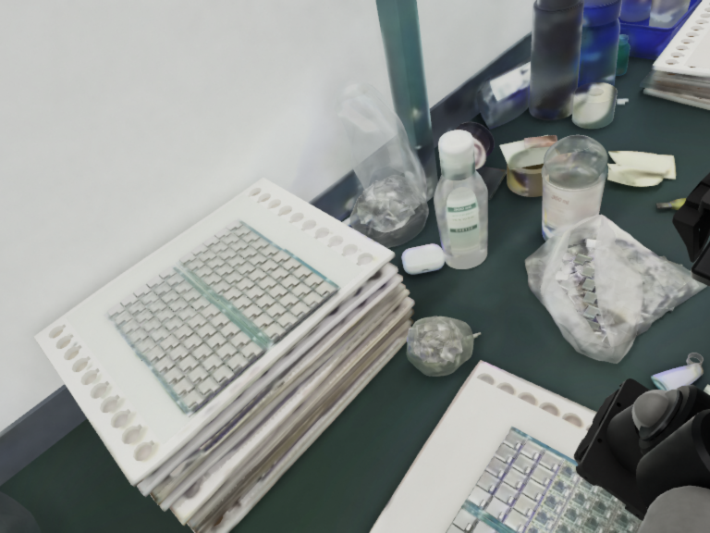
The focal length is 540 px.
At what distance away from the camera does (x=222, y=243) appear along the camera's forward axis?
0.722 meters

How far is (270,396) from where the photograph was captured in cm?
60.6

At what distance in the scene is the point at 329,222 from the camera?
721 mm

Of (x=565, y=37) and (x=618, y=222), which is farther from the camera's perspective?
(x=565, y=37)

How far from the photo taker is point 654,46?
111.8 centimetres

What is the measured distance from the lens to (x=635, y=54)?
115.3 cm

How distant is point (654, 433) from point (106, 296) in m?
0.629

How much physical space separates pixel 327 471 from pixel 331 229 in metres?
0.305

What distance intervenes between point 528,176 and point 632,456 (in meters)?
0.560

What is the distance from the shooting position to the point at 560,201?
76.3cm

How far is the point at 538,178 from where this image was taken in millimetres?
892

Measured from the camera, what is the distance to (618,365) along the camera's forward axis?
26.72 inches

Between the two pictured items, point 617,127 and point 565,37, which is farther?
point 617,127

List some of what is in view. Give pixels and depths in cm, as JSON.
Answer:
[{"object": "dark grey bottle", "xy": [554, 40], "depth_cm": 95.1}, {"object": "white tray", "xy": [557, 406], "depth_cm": 64.4}]

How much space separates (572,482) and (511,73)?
828mm

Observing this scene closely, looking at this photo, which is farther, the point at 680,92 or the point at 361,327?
the point at 680,92

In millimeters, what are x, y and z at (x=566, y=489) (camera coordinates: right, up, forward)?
(224, -237, 573)

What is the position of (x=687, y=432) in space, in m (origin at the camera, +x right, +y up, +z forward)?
(0.182, -0.091, 0.297)
